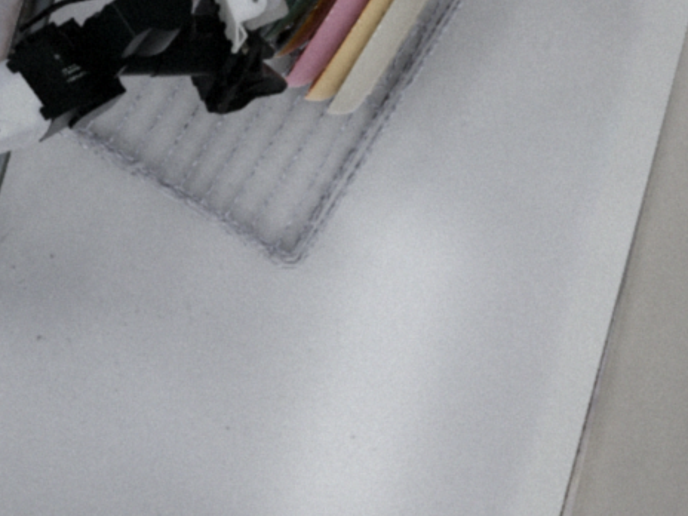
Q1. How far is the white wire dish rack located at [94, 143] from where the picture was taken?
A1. 1.44 meters

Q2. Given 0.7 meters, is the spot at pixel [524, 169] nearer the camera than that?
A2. nope

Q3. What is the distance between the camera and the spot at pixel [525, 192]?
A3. 1.54 meters

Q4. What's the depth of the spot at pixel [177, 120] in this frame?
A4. 1.52 meters

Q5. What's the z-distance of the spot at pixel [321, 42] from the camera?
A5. 1.34 meters

